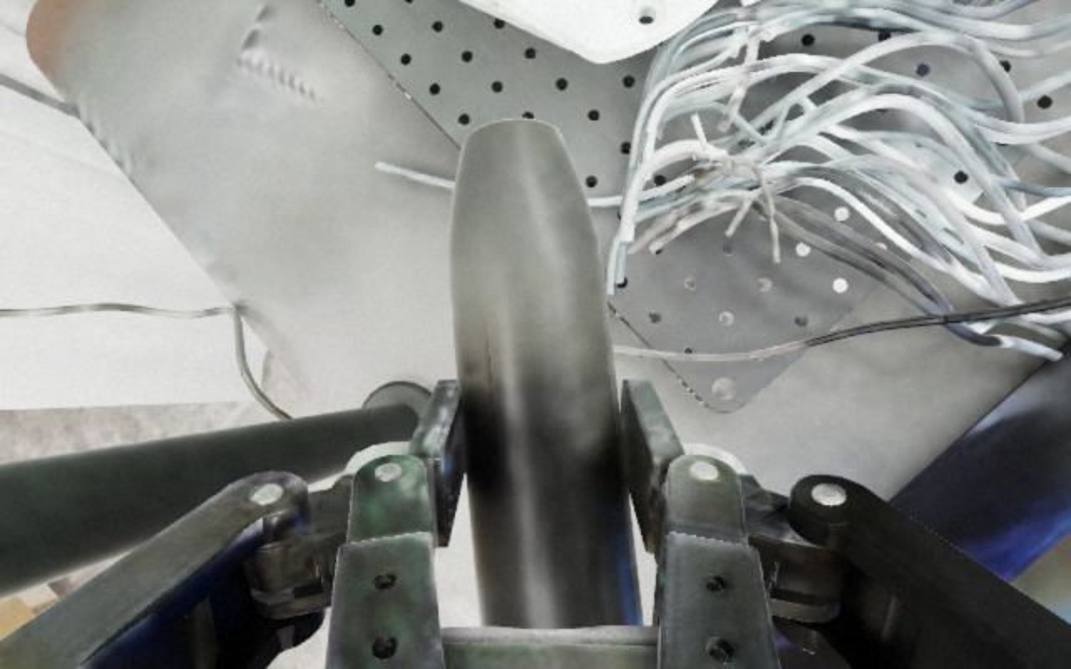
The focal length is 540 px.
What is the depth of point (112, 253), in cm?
75.0
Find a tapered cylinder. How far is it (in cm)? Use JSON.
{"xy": [506, 216], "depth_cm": 11.8}
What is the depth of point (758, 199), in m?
0.259
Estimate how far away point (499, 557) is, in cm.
11.7
